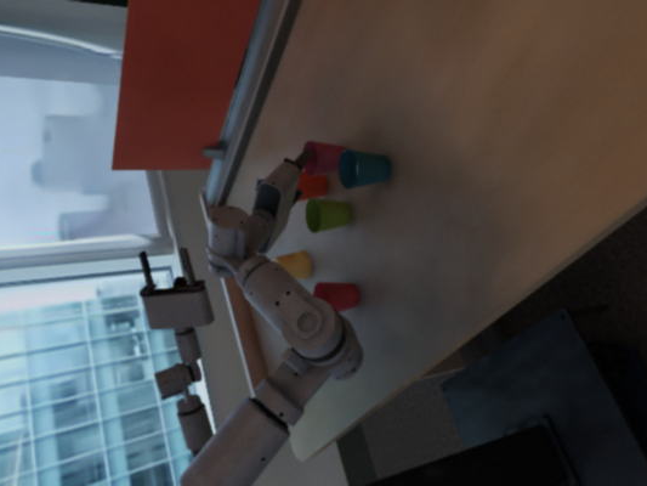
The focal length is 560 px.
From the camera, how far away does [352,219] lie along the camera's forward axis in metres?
1.223

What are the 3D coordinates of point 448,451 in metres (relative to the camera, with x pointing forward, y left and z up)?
(2.167, -0.490, -0.816)

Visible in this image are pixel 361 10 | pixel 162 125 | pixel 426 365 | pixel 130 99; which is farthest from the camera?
pixel 162 125

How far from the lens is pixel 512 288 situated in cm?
82.1

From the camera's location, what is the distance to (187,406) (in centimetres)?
140.3

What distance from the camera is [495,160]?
831mm

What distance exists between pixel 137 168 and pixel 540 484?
142.9cm

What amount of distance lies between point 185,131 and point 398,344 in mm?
978

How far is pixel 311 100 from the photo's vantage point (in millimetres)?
1352

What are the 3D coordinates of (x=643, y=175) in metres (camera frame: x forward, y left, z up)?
(0.628, -0.369, 0.078)

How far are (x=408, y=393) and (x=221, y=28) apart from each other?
1.646 meters

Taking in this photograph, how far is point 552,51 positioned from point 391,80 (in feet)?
1.229

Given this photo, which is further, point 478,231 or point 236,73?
point 236,73

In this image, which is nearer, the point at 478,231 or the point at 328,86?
the point at 478,231

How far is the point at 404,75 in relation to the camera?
39.95 inches

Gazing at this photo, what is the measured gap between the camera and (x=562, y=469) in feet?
4.272

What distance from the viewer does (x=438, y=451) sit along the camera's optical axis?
222.3 centimetres
